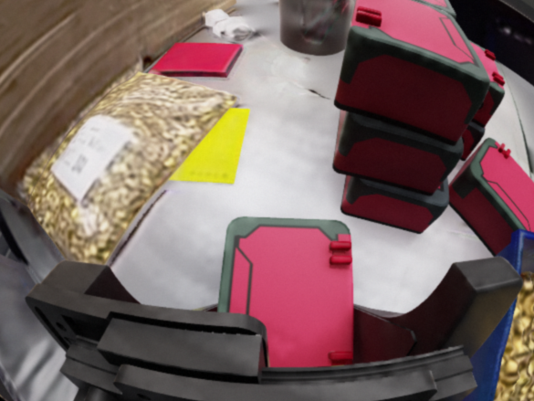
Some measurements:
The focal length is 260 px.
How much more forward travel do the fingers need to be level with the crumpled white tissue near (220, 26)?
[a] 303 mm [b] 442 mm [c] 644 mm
a
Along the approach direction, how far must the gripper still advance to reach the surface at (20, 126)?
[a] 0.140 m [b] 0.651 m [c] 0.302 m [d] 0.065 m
d
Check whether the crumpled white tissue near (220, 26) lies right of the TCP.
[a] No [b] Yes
a
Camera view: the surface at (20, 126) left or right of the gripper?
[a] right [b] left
b
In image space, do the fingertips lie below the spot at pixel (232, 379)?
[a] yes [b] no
b
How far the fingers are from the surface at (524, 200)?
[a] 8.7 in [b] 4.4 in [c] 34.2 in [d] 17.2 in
a
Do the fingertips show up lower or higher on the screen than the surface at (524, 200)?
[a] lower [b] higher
a
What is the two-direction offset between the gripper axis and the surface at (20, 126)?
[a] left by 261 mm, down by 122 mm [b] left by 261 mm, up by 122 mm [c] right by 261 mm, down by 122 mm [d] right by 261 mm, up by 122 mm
b
